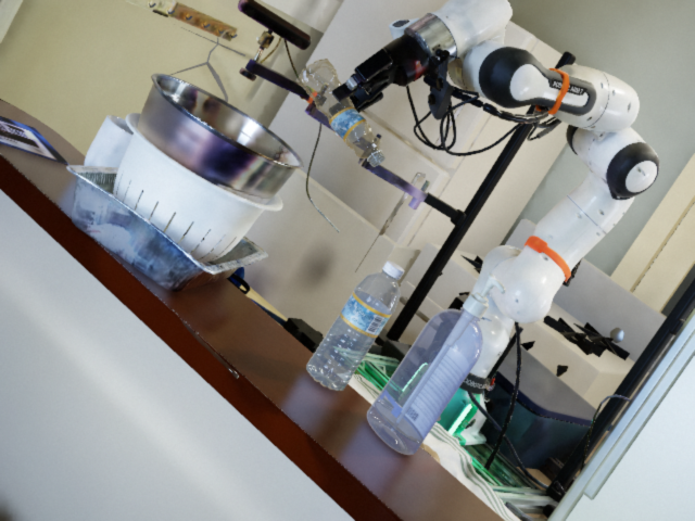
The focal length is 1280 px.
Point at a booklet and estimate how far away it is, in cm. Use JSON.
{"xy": [39, 148], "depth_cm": 206.8}
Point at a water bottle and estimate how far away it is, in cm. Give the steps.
Pixel: (328, 358)
Endpoints: (320, 383), (389, 275)
Size in the image = sqrt((389 - 320)^2 + (383 - 275)^2) = 128 px
Actual size ≈ 18.0 cm
Distance from the camera = focal length * actual size / size in the image = 1280 * 18.0 / 128 = 180.0 cm
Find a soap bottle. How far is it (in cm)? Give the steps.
Pixel: (456, 354)
Endpoints: (384, 442), (471, 313)
Size in the image = sqrt((471 - 384)^2 + (442 - 313)^2) = 156 px
Actual size ≈ 21.0 cm
Distance from the camera = focal length * actual size / size in the image = 1280 * 21.0 / 156 = 172.3 cm
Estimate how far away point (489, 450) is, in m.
2.676
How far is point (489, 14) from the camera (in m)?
2.124
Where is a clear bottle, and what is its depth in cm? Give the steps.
Pixel: (324, 80)
Endpoints: (308, 65), (381, 162)
Size in the image = sqrt((381 - 308)^2 + (162 - 65)^2) = 121 px
Actual size ≈ 19.7 cm
Distance from the camera = focal length * actual size / size in the image = 1280 * 19.7 / 121 = 208.4 cm
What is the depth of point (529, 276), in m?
2.443
